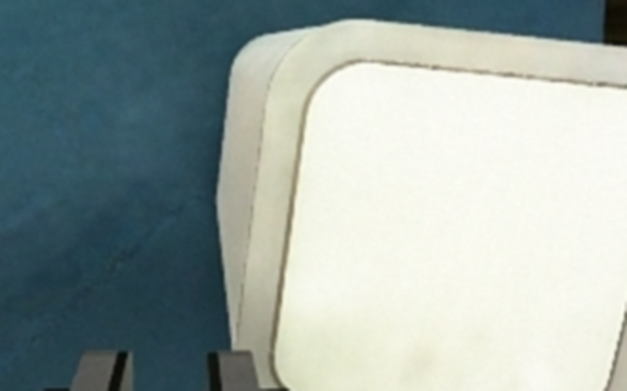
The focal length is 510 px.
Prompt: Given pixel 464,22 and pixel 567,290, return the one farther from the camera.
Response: Pixel 464,22 is further away.

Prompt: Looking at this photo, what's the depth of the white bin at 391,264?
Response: I'd say 17.9cm.

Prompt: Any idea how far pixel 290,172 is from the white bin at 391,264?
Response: Close to 4.5cm.

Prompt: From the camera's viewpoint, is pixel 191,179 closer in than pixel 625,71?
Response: no

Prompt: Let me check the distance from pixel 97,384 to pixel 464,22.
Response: 32.0cm or so.

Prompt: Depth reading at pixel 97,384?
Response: Pixel 97,384 sits about 6.9cm away.

